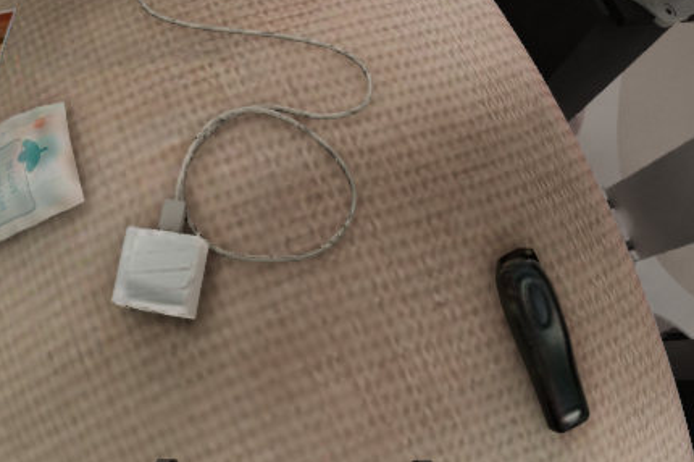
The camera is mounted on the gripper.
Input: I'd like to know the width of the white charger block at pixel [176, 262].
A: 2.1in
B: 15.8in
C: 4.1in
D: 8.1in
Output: A: 2.1in
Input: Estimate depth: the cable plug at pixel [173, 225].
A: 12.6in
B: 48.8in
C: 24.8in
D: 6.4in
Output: A: 12.6in
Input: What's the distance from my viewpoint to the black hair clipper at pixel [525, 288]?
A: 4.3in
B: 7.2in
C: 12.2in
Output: C: 12.2in
